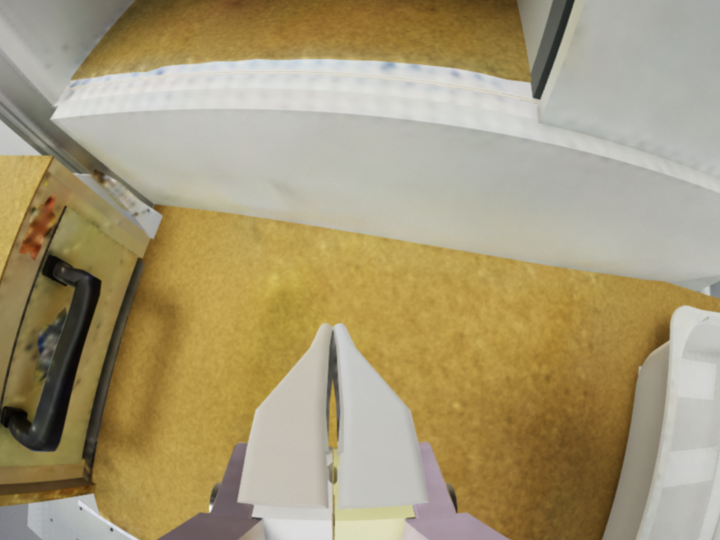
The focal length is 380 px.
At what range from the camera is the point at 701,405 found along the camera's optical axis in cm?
34.8

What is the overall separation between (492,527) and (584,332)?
257 mm

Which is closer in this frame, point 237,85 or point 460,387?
point 237,85

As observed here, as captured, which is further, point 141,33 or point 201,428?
point 201,428

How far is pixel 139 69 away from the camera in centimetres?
28.9

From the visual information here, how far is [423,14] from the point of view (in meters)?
0.277

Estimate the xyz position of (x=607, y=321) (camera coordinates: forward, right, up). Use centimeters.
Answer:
(40.8, 31.9, -6.8)

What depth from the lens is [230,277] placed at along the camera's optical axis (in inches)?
18.69

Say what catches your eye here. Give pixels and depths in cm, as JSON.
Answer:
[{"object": "drawer", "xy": [86, 286], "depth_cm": 31.9}]

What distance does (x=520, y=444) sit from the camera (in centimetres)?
37.6

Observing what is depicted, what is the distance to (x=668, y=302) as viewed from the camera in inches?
15.86

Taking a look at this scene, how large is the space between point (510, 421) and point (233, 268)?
1.301 ft

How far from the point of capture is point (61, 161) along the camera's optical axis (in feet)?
1.203

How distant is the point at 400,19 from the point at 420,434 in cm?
42.1

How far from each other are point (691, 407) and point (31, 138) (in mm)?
930

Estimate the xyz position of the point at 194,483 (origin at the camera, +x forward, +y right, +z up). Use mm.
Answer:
(390, -203, -274)

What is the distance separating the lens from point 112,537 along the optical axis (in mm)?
524

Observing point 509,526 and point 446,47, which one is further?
point 509,526
